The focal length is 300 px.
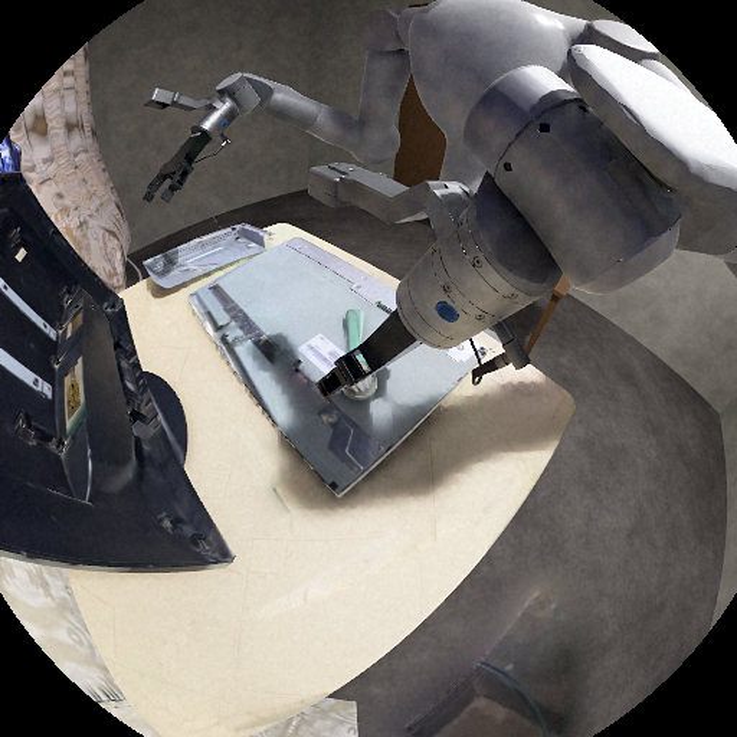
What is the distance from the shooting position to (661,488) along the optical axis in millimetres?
819

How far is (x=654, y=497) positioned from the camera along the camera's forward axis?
2.619ft

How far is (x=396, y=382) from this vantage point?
0.351m

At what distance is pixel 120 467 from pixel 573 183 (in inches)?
11.49

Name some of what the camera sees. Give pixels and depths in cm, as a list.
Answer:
- green handled brush (354, 331): 38.6 cm
- grey perforated cover (167, 275): 52.0 cm

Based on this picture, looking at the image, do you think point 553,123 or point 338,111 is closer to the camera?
point 553,123

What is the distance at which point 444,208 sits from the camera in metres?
0.126

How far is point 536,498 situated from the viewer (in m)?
0.857

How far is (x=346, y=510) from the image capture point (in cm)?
27.0

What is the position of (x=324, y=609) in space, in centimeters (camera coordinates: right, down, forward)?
(-3.9, 21.5, 20.2)

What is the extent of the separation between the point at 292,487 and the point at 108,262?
3.805 feet

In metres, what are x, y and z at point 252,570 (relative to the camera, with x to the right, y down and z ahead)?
(-0.109, 0.190, 0.219)

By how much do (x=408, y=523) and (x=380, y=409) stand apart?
5.02 inches

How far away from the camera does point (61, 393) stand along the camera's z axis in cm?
16.0

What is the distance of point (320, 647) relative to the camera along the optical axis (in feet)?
0.578

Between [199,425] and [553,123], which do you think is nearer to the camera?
[553,123]

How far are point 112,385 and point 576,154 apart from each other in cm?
35.7

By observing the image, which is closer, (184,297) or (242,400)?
(242,400)
